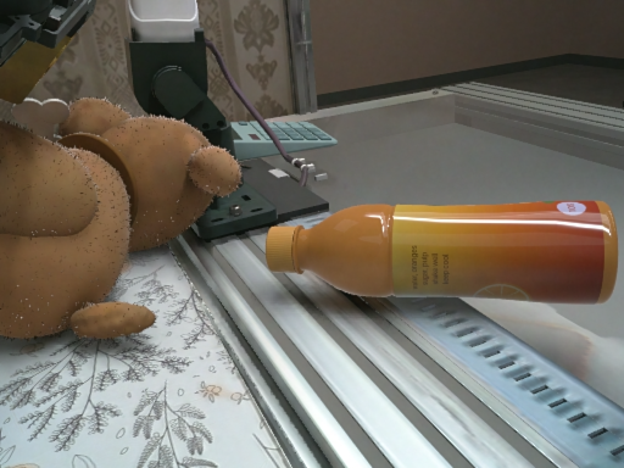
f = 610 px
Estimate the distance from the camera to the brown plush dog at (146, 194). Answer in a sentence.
I'd say 44.4 centimeters.

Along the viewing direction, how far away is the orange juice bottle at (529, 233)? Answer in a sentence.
It's about 34.1 centimeters away.

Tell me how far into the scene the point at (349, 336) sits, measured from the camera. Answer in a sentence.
Its depth is about 35.9 centimeters.

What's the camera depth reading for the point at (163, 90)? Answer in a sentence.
I'd say 49.7 centimeters.

